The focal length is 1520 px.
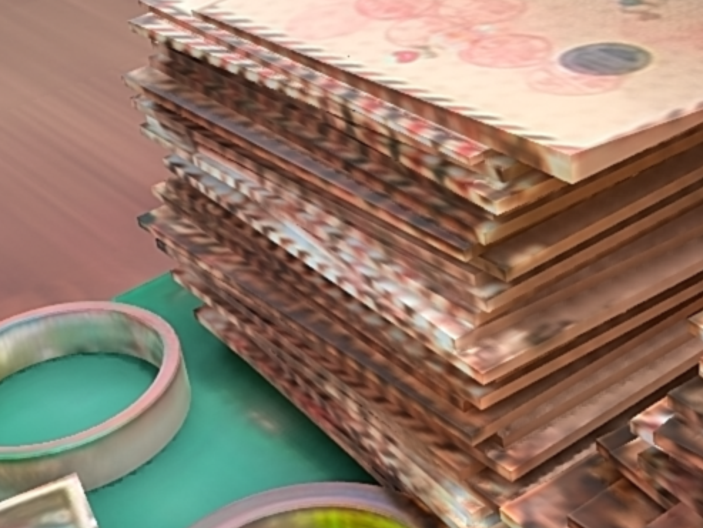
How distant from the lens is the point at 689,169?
1.380 ft

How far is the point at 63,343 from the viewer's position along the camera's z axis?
54.8 cm

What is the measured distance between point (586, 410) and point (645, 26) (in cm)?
11.2

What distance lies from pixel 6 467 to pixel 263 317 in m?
0.091

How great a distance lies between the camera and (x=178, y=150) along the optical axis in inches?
20.03

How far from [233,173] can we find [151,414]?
3.17 inches

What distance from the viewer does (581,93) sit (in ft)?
1.297

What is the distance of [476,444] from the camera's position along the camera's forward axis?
413 millimetres

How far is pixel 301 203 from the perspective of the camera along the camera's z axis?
456mm

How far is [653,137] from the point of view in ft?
1.225

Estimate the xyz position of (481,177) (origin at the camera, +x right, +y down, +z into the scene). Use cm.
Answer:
(3.3, -2.2, 38.9)

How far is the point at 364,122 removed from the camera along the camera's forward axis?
421mm

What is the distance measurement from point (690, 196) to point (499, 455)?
9.3 centimetres

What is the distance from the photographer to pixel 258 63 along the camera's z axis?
0.459 meters

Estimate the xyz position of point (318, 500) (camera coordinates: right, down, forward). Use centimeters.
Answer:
(-0.9, 6.8, 44.3)

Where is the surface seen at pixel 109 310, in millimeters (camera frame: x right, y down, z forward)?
(-84, 16, 538)

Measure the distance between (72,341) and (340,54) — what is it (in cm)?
16.9

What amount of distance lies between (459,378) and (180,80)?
15.7cm
